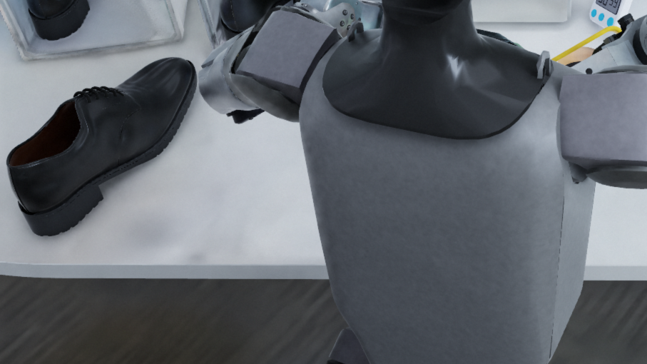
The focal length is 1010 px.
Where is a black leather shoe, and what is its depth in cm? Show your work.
Position in the image: (107, 148)
Edges: (71, 98), (131, 169)
Apparent size = √((131 - 71)² + (169 - 98)²) = 93 px
Physical size ≈ 11.4 cm
Distance from the camera = focal length × physical size / apparent size = 1010 × 11.4 / 93 = 123.8 cm
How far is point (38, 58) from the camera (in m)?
1.43
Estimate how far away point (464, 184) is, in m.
0.68
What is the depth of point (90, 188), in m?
1.18
